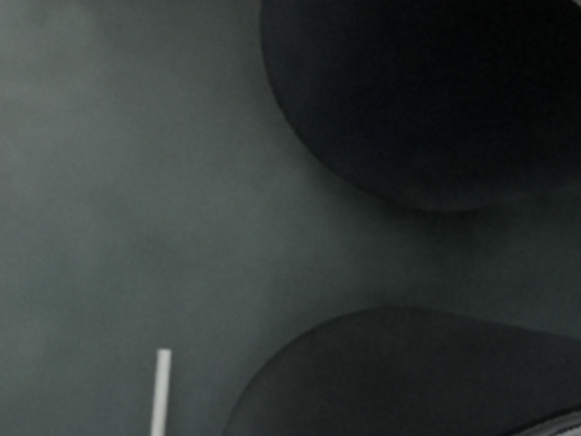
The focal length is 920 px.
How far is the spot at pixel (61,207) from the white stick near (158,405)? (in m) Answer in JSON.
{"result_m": 0.057}
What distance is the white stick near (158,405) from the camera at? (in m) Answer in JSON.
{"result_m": 0.228}
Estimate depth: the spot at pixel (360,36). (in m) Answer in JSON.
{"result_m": 0.133}
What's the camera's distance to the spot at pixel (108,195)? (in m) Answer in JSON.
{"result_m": 0.234}
